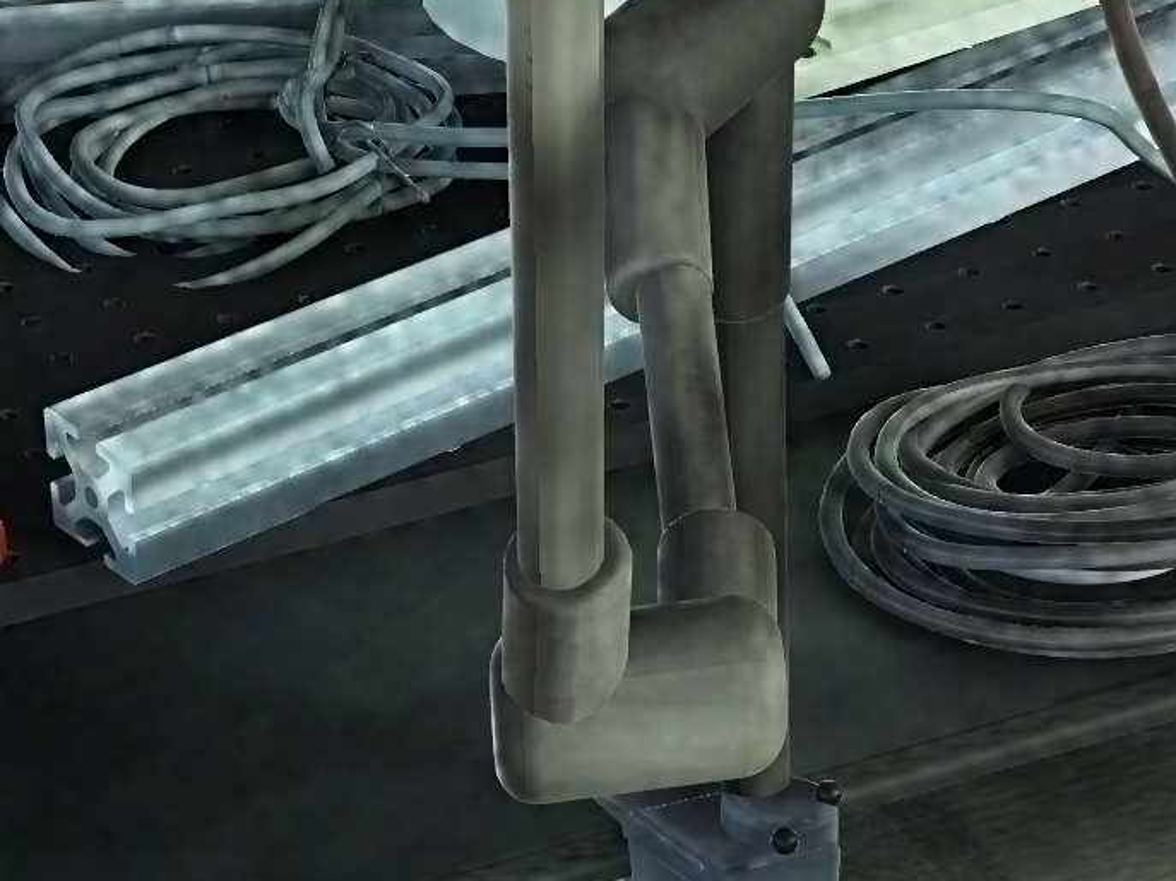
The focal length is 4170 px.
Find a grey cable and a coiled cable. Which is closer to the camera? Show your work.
Grey cable: at (266, 74), depth ≈ 130.9 cm
Coiled cable: at (1053, 421), depth ≈ 115.0 cm
Compare the depths: 115.0 < 130.9
Answer: coiled cable
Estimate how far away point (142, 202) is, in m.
1.250
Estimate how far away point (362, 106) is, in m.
1.311
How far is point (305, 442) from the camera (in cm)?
111.6
